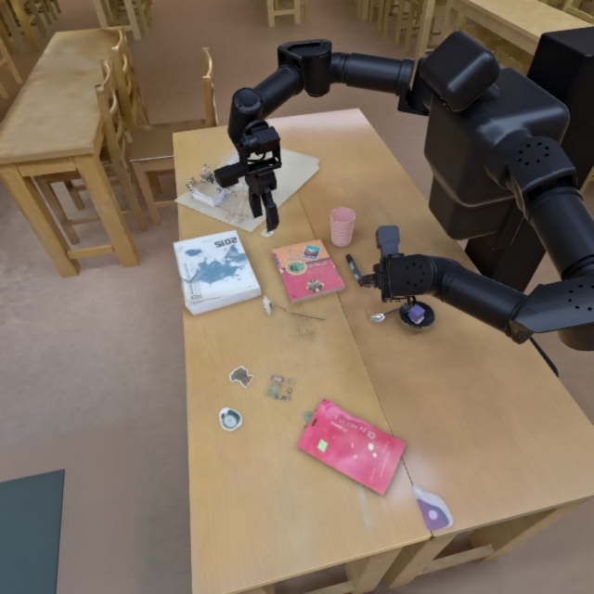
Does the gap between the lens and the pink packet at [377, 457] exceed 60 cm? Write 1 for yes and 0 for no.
1

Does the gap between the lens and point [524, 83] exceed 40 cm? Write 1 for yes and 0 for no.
1

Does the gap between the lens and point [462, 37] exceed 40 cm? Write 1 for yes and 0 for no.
1

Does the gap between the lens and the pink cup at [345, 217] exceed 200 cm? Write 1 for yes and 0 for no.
0

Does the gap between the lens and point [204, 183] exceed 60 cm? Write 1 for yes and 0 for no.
1

